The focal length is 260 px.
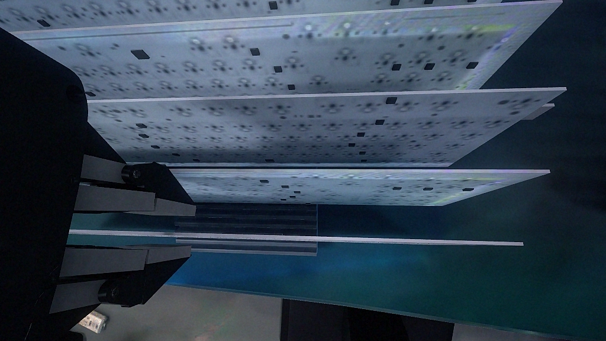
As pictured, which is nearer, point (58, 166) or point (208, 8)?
point (58, 166)

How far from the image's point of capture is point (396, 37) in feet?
0.45

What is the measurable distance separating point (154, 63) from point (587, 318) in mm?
446

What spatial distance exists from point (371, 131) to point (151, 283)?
0.474ft

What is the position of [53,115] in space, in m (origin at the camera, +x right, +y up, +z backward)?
(-0.059, 0.013, -0.063)

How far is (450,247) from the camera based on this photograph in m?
0.27

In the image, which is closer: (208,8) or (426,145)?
(208,8)

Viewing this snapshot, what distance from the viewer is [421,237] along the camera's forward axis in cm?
27.0

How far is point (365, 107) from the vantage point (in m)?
0.14

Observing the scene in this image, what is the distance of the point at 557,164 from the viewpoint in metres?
0.25

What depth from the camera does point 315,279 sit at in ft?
0.95

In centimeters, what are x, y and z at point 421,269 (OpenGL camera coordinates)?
(12.4, -10.3, -27.5)

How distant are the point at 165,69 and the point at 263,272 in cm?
22.2

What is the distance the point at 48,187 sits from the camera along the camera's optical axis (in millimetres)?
62

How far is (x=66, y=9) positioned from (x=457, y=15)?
22.9 cm

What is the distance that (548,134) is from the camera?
0.799ft

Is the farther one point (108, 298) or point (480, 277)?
point (480, 277)
